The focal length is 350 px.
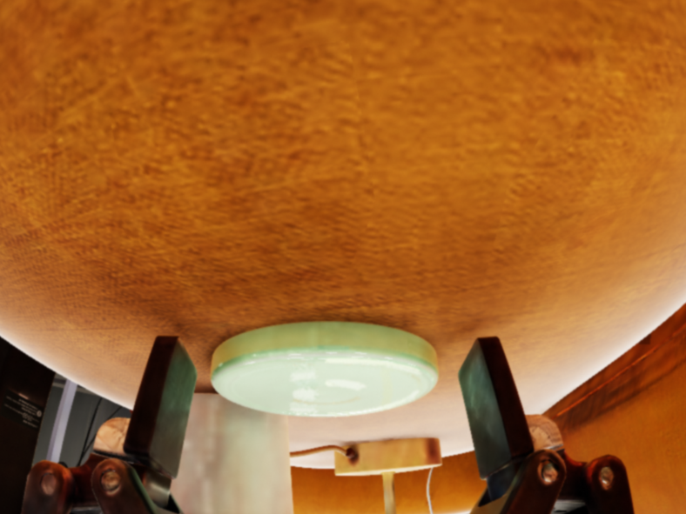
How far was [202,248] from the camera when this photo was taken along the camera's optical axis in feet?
0.224

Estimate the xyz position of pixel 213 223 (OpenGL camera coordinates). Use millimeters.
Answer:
(-25, 7, -63)

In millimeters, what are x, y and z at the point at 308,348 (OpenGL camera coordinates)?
(-9, -24, -89)

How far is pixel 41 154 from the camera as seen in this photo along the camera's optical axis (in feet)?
0.147

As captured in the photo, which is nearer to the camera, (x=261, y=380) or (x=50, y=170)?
(x=50, y=170)

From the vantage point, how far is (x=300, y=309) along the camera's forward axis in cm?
8.9

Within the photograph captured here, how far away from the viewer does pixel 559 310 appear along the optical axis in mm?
101

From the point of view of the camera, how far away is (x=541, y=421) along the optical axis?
7.5 centimetres

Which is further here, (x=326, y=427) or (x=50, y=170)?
(x=326, y=427)

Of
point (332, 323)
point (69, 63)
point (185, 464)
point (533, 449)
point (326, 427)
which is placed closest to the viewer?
point (69, 63)

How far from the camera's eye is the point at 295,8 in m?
0.034

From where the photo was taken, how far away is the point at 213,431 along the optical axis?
0.449 ft

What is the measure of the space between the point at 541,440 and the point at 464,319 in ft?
0.140

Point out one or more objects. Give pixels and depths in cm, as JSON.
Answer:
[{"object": "green jar lid", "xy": [408, 370], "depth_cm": 10.0}, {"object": "white table lamp", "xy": [421, 450], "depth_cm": 30.3}]

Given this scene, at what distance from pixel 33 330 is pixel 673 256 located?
0.826 ft

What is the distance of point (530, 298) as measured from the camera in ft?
0.301

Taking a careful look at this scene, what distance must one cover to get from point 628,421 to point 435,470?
1.780ft

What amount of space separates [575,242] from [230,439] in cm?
15.3
